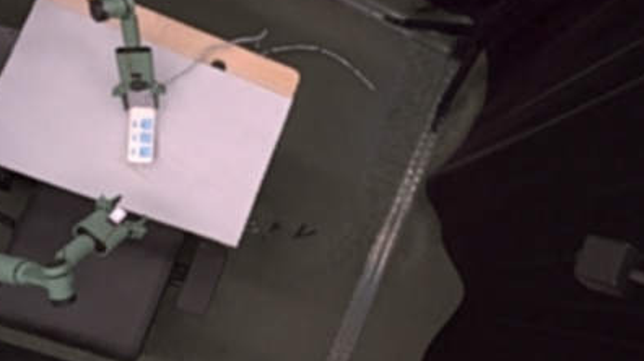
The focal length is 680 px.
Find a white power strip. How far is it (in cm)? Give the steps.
Location: (142, 126)
Opposite edges: (140, 167), (143, 102)
Size in pixels = sqrt((143 - 140)^2 + (167 - 102)^2) = 65 px
Physical size: about 19.4 cm
Depth = focal length * physical size / size in pixels = 680 * 19.4 / 65 = 203.0 cm
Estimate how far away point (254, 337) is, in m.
2.65
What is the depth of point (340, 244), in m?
2.78
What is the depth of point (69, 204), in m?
2.14
